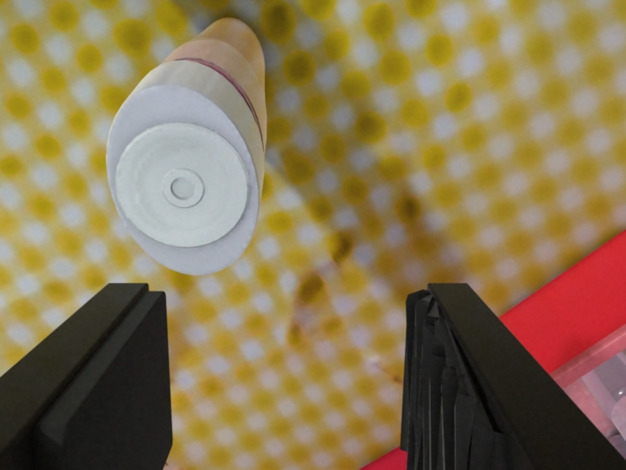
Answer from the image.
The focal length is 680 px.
Would the spot at column 399, row 208 be more than 700 mm from the camera in this shot? Answer yes or no.

No.

distance from camera to the spot at column 453, row 231?

312 mm.

Report the depth value at the spot at column 453, row 248.

315 mm.

What distance is the spot at column 270, row 42 from the camera at?

275 mm.

Need depth of the spot at column 236, row 11 from the camera.

269 mm.

Please report the distance between the lens and the spot at column 611, row 290.

281 mm.

